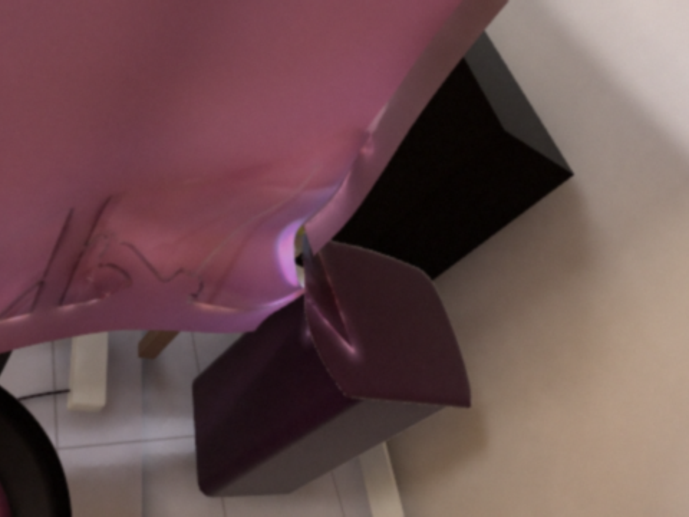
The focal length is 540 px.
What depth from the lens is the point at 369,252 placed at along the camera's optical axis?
3.149ft

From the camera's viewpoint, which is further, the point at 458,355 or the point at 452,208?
the point at 452,208

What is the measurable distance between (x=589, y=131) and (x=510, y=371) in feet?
1.664

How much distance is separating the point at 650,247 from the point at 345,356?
586 mm

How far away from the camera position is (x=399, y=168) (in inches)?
43.54

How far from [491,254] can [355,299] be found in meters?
0.470

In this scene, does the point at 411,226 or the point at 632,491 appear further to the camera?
the point at 411,226

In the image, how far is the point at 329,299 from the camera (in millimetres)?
817

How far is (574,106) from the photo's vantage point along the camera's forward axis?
1.127m

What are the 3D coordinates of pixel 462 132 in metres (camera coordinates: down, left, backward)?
(-0.230, -0.217, -0.994)

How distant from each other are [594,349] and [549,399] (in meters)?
0.130

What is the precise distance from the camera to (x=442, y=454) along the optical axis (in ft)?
3.873

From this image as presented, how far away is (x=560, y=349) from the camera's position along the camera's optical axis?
3.382ft

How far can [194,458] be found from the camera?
1085mm

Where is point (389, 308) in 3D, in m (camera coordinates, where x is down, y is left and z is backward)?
(0.082, -0.075, -0.901)

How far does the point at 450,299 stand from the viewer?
4.146 ft

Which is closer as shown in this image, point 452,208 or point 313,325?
point 313,325
